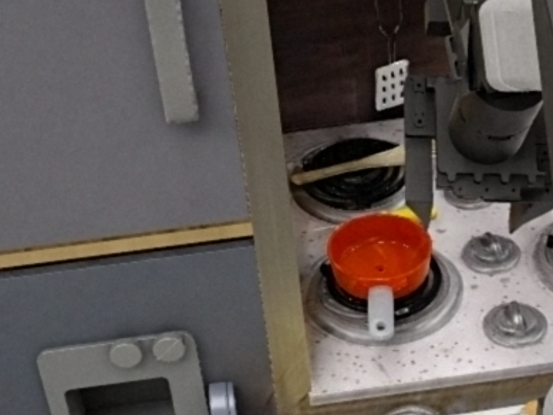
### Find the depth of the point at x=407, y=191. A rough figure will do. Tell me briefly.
The scene depth at the point at x=407, y=191 is 0.97 meters.

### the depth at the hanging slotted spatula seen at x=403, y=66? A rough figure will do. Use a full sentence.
In camera coordinates, the hanging slotted spatula seen at x=403, y=66 has a depth of 1.30 meters.

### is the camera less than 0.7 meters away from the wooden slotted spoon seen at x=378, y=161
no

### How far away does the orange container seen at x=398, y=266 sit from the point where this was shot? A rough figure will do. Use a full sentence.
The camera sees the orange container seen at x=398, y=266 at a depth of 1.12 meters.

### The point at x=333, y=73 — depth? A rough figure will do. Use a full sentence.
The estimated depth of the point at x=333, y=73 from the camera is 1.31 meters.

